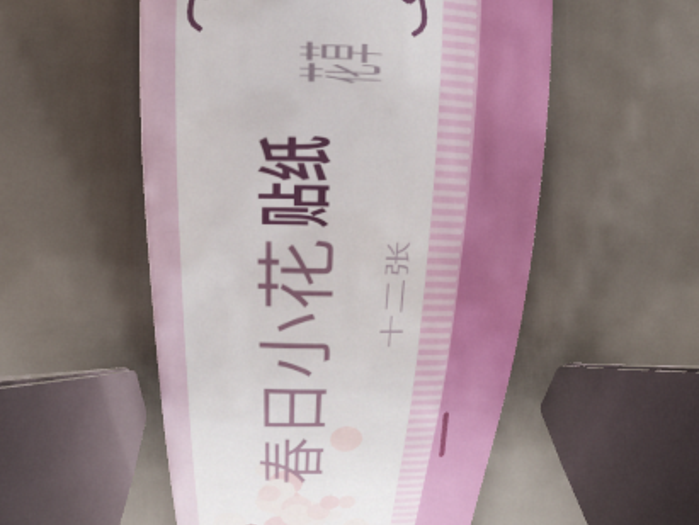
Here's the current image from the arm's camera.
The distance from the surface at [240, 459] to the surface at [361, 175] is 6 centimeters.
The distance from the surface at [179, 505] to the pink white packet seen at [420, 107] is 9 centimeters.
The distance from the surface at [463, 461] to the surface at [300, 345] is 4 centimeters.
